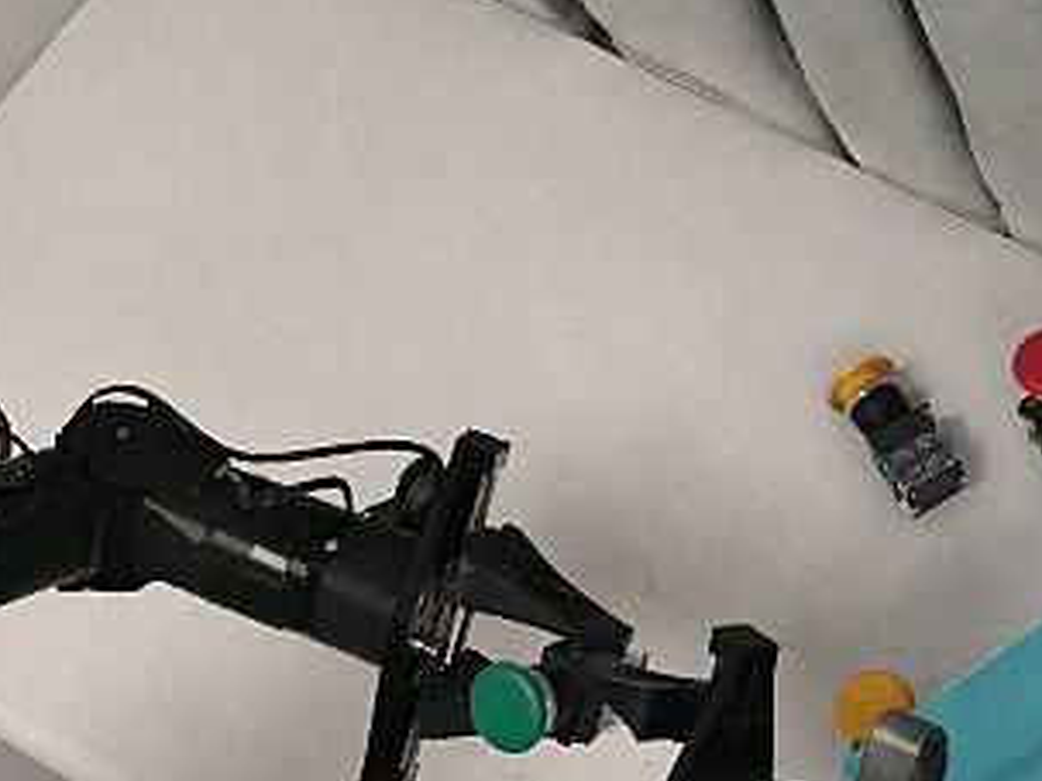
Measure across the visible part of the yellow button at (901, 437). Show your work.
Actual span ≈ 8.1 cm
Edge pixels: (850, 365), (945, 500)
Span in pixels = √((945 − 850)² + (500 − 365)²) = 165 px
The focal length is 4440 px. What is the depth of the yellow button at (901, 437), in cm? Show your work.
Distance from the camera = focal length × actual span ÷ span in pixels = 4440 × 8.1 ÷ 165 = 218.0 cm
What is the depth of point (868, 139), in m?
2.17
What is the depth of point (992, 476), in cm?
215.3
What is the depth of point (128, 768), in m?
2.19
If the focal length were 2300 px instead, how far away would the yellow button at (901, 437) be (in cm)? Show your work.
Distance from the camera = focal length × actual span ÷ span in pixels = 2300 × 8.1 ÷ 165 = 112.9 cm
